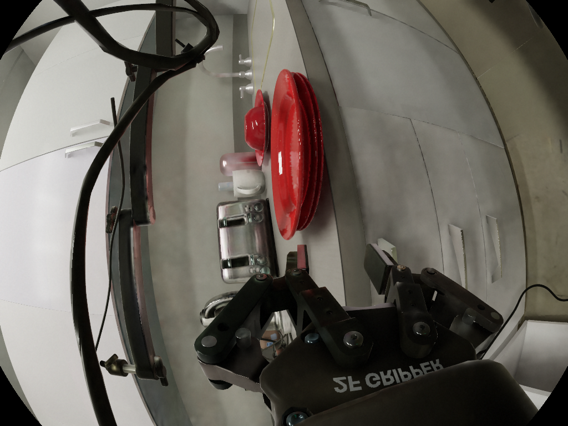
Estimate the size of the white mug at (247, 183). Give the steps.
Actual span ≈ 11.2 cm
Edges: (232, 183), (265, 183)
Apparent span = 265 − 232 = 33 px
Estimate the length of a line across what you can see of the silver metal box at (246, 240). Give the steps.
Actual span ≈ 17.4 cm
Edges: (218, 244), (273, 237)
Apparent span = √((273 − 218)² + (244 − 237)²) = 55 px
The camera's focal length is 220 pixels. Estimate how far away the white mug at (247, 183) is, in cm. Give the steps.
Depth = focal length × actual span ÷ apparent span = 220 × 11.2 ÷ 33 = 74.7 cm
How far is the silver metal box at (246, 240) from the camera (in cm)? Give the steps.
Depth = focal length × actual span ÷ apparent span = 220 × 17.4 ÷ 55 = 69.6 cm
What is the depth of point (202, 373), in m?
0.75
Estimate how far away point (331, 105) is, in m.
0.30
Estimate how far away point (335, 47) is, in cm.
36.6
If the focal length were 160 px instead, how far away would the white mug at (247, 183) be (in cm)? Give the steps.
Depth = focal length × actual span ÷ apparent span = 160 × 11.2 ÷ 33 = 54.3 cm
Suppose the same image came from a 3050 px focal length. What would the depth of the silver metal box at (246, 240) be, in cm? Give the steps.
Depth = focal length × actual span ÷ apparent span = 3050 × 17.4 ÷ 55 = 964.9 cm
